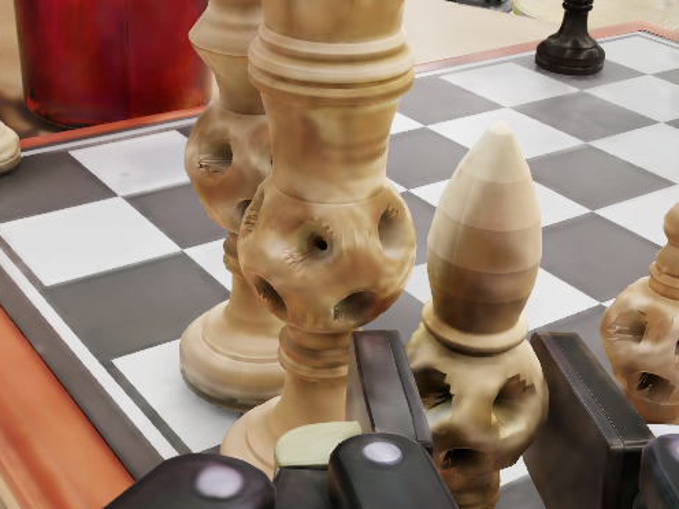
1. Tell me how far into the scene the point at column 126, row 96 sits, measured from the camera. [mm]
Approximately 412 mm.
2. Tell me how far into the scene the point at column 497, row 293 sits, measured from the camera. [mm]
Approximately 145 mm.
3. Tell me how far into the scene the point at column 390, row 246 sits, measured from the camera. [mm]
Approximately 187 mm.
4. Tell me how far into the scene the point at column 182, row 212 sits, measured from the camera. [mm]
Approximately 319 mm.
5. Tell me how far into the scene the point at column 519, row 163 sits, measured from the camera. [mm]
Approximately 141 mm.
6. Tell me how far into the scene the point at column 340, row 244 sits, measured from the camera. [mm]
Approximately 177 mm.
